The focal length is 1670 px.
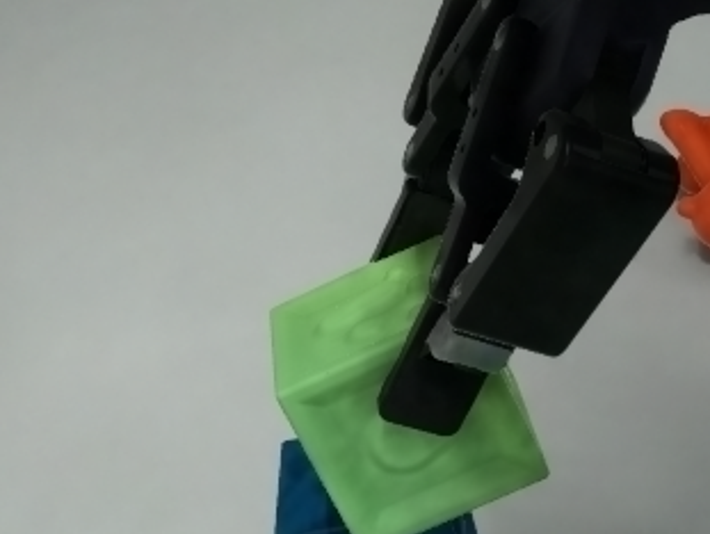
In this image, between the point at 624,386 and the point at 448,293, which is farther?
the point at 624,386

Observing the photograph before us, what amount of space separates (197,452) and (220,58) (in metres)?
0.41

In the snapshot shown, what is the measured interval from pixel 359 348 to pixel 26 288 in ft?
1.62

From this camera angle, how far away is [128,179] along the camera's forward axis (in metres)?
0.96

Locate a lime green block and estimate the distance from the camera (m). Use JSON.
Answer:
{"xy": [489, 462], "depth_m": 0.433}

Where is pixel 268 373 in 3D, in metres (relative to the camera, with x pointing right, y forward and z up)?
(-0.040, 0.766, -0.049)

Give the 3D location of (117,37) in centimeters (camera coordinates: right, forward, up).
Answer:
(-16.4, 114.7, 15.8)

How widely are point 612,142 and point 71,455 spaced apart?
17.89 inches

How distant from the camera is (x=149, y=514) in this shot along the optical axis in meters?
0.70

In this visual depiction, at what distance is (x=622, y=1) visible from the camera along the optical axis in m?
0.36

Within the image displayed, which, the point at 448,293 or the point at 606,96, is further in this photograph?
the point at 448,293

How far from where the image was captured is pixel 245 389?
760 mm

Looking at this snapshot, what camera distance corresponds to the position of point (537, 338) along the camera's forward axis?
37.7 centimetres

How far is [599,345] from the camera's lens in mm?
723

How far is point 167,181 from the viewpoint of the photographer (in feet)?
3.12

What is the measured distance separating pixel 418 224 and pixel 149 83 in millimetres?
640

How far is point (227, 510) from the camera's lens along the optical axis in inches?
27.18
